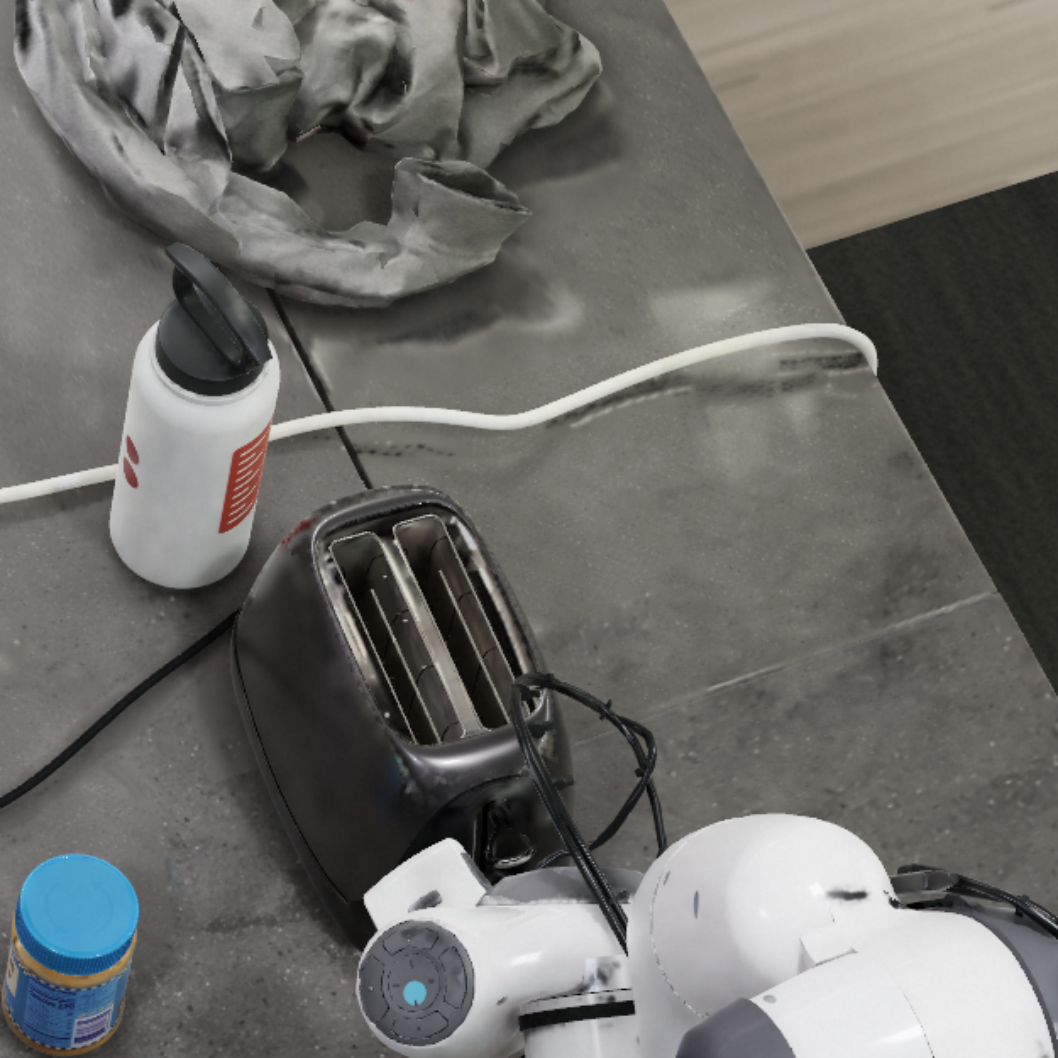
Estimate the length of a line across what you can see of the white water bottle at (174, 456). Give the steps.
True span: about 9.0 cm
Endpoints: (120, 447), (262, 471)
Apparent span = sqrt((262 - 120)^2 + (471 - 447)^2) = 144 px
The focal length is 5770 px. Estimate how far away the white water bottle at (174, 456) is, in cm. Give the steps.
Distance from the camera = focal length * true span / apparent span = 5770 * 9.0 / 144 = 360.6 cm
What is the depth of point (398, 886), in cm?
331.0
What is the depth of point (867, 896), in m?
2.850
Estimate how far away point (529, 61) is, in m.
3.926
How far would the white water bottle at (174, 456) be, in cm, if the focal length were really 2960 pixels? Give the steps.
Distance from the camera = focal length * true span / apparent span = 2960 * 9.0 / 144 = 185.0 cm
